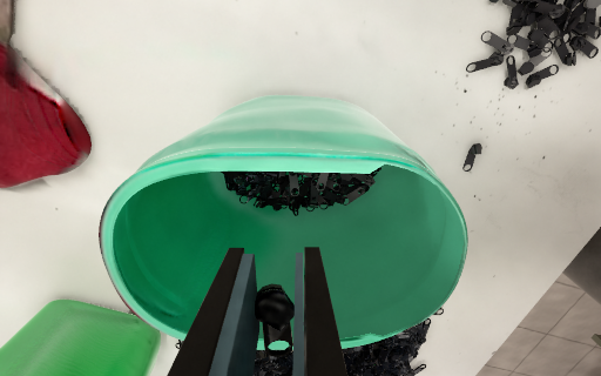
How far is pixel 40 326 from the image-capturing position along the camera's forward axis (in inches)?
14.07

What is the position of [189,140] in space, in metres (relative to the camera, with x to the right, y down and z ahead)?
(-0.056, -0.024, 0.154)

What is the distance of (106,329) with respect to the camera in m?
0.38

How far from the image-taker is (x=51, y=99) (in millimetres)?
289

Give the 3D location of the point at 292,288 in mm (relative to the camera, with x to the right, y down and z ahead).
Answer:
(-5, 72, 219)

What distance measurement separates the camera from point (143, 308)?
0.16m

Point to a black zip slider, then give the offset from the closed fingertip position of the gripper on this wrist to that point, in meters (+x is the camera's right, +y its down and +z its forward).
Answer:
(519, 41), offset (0.206, -0.163, 0.188)

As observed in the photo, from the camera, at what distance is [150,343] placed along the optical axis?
0.40 meters

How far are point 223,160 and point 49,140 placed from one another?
0.890ft

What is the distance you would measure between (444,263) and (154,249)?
17.3 cm

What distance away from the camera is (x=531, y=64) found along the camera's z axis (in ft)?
0.93

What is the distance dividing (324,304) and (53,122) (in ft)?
1.12

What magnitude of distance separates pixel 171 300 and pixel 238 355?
0.14 m

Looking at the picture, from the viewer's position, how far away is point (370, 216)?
28.3cm

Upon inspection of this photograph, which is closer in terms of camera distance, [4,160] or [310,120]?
[310,120]

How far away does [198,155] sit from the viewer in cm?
12.8

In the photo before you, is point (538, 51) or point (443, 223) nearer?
point (443, 223)

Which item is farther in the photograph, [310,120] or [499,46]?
[499,46]
